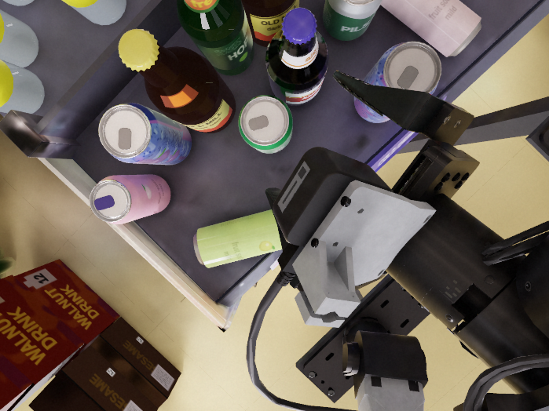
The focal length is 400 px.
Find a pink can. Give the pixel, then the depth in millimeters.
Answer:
[138,202], 463 millimeters

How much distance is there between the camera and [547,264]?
6.33 inches

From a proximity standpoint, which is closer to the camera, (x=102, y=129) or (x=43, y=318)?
(x=102, y=129)

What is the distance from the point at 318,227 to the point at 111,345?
6.018ft

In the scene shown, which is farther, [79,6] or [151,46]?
[79,6]

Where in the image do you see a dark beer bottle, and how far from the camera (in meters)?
(299,38), 0.350 meters

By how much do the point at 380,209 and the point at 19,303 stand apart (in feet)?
5.73

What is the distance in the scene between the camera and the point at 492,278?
0.20 metres

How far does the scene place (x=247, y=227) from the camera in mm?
541

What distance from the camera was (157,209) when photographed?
550 millimetres

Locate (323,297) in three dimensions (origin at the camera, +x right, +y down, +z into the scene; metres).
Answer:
(0.020, 0.038, 0.166)

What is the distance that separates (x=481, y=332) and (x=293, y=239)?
10.6 centimetres

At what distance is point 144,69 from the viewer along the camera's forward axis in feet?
0.99

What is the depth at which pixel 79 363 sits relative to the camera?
1611mm

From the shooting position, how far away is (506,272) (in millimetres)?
198

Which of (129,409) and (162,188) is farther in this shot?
(129,409)

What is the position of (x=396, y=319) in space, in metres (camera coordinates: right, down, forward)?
(0.173, 0.162, 0.573)

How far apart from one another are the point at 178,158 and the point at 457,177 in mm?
401

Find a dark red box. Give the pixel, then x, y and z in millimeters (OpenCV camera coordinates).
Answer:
(33,346), at (-870, 508, 1425)

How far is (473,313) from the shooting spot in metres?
0.21

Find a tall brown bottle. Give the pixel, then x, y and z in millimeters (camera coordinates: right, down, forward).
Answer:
(177,86), at (-88, -109, 365)
